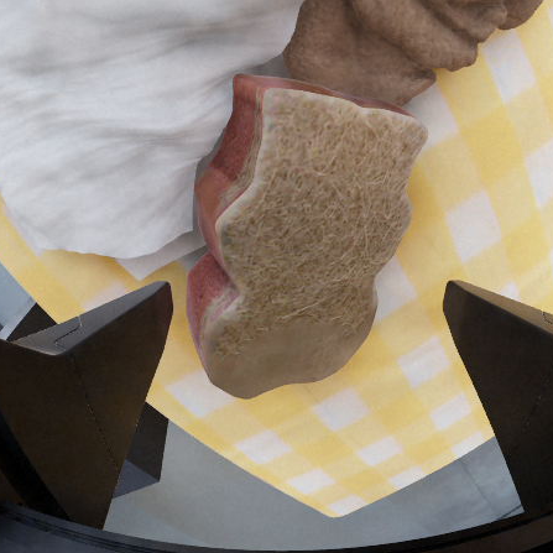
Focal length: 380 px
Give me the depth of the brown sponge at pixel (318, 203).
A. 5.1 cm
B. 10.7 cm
B
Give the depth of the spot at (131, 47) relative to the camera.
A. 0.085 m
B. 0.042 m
A
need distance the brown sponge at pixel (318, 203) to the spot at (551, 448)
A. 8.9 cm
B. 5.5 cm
A
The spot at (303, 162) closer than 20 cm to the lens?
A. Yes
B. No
A
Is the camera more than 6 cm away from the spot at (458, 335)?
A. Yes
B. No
A
